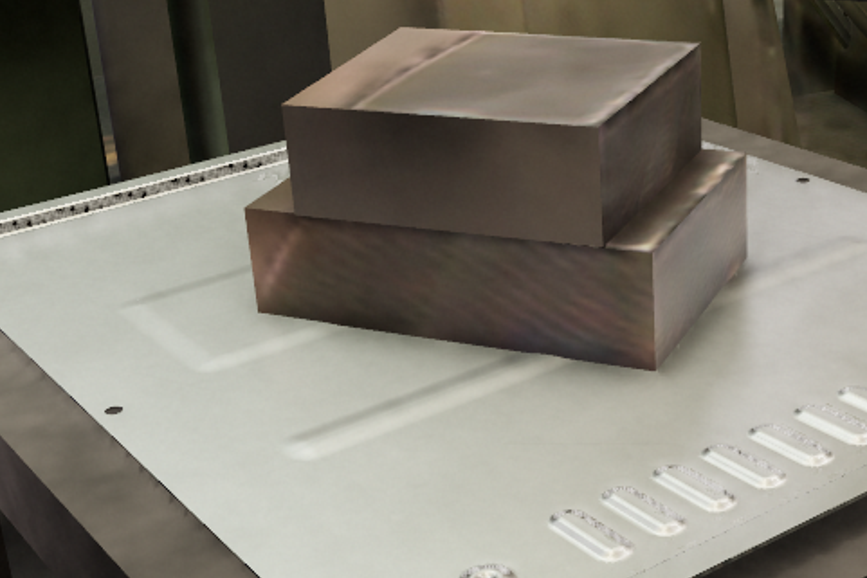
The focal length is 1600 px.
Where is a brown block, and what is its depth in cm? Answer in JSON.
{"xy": [642, 308], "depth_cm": 38.0}
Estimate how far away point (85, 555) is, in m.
0.349
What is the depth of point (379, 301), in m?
0.415
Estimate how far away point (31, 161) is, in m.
1.240
